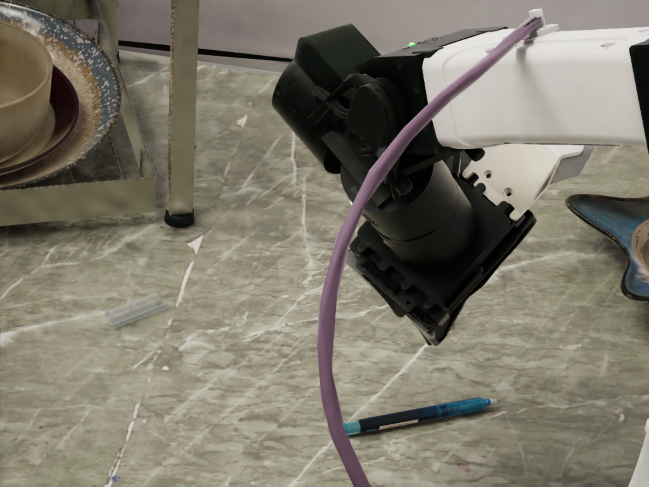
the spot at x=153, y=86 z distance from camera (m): 1.78
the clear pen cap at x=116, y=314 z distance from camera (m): 1.47
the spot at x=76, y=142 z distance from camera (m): 1.62
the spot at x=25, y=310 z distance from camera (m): 1.49
